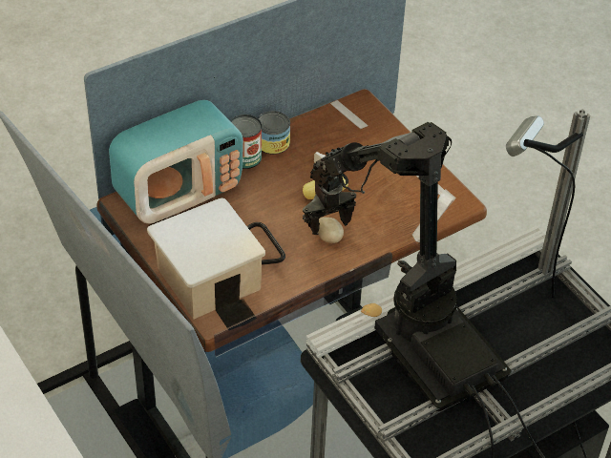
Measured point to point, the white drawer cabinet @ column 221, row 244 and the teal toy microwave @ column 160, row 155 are 0.20 meters apart.
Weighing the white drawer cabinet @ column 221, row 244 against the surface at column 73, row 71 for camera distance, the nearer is the white drawer cabinet @ column 221, row 244.
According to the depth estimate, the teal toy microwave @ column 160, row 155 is 2.31 meters from the camera.
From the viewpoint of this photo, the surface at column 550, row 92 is 3.69 meters away.
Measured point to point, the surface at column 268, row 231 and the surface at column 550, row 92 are 1.58 meters apart.
